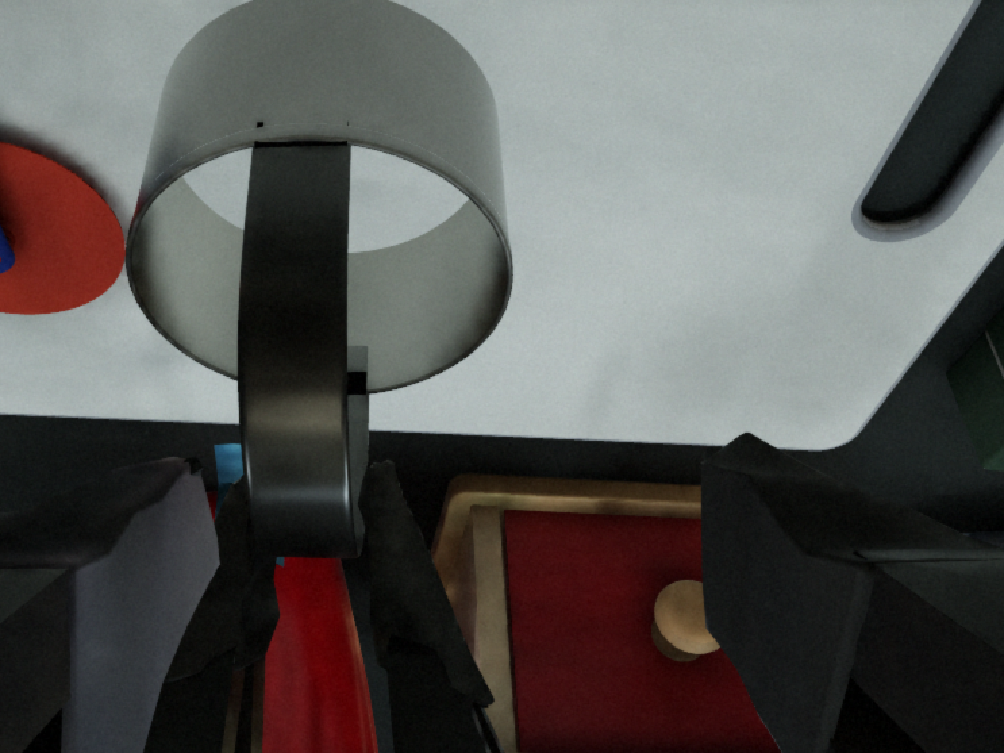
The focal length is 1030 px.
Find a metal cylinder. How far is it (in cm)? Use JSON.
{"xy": [265, 306], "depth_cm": 11.9}
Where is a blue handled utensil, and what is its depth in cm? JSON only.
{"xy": [60, 233], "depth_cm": 25.2}
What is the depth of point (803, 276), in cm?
27.4
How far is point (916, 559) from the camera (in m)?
0.07
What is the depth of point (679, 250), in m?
0.27
